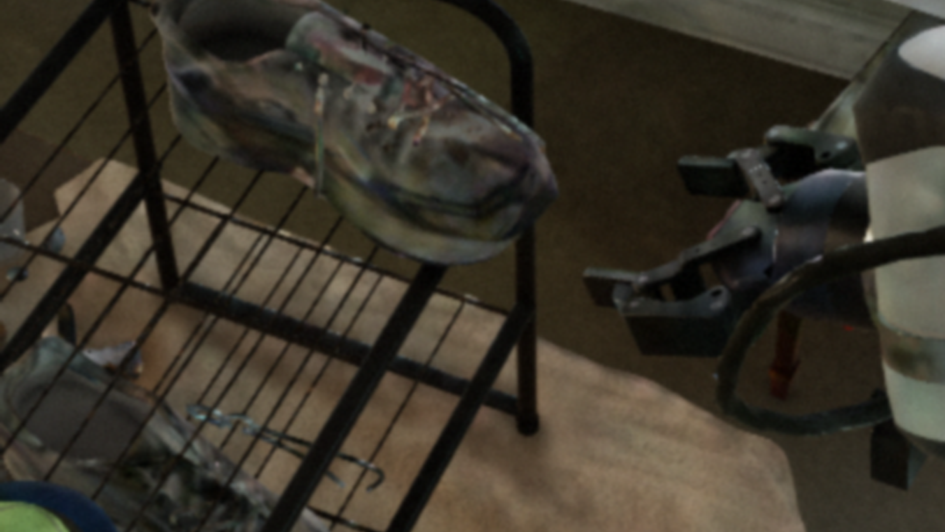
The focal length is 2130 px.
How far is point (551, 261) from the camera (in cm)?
264.5
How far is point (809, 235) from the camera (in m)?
1.001
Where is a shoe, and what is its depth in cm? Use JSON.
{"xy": [460, 189], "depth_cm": 118.9}
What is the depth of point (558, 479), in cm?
150.0
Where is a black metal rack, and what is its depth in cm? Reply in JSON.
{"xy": [323, 456], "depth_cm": 113.0}
